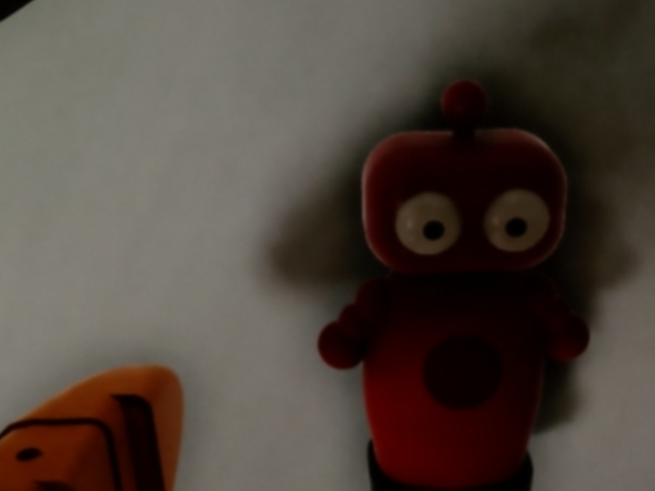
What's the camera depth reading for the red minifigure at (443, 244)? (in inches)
3
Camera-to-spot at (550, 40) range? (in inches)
3
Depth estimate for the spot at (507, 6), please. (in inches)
3
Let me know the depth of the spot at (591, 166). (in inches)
3
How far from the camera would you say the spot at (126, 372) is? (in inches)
3
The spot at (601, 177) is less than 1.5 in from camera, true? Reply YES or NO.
NO
